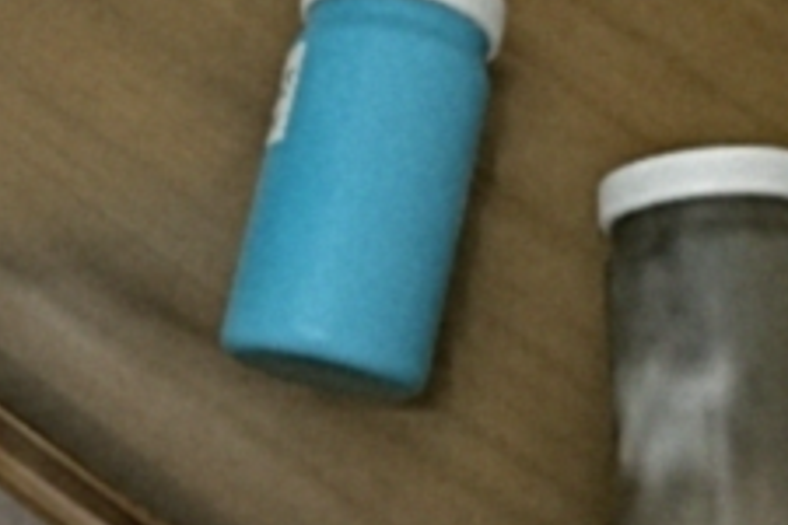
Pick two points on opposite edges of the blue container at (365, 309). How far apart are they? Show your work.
Real size ≈ 4.0 cm
Opposite edges: (263, 170), (461, 214)
Size in the image = √((461 − 263)² + (214 − 170)²) = 203 px
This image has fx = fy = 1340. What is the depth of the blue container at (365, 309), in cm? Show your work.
Depth = focal length × real size / size in the image = 1340 × 4.0 / 203 = 26.4 cm
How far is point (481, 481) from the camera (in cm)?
28.8
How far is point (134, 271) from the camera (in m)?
0.294
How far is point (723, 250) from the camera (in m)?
0.254
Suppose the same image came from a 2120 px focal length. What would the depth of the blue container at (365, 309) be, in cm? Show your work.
Depth = focal length × real size / size in the image = 2120 × 4.0 / 203 = 41.8 cm
